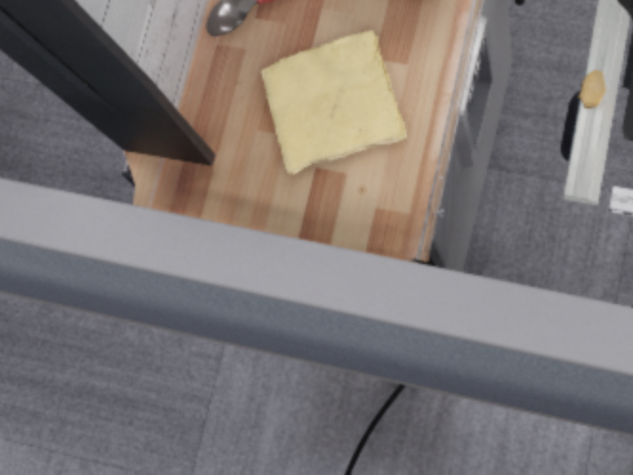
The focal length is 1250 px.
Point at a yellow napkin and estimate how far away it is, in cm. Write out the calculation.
Position in the image: (331, 116)
Endpoints: (273, 119), (389, 83)
Apparent span = √((389 - 273)² + (119 - 83)²) = 121 px
Physical span ≈ 10.9 cm
Distance from the camera = focal length · physical span / apparent span = 1250 · 10.9 / 121 = 112.6 cm
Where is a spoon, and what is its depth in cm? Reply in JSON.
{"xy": [232, 6], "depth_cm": 115.1}
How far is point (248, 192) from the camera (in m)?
1.12
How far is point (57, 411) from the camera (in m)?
1.71
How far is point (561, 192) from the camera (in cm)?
167.6
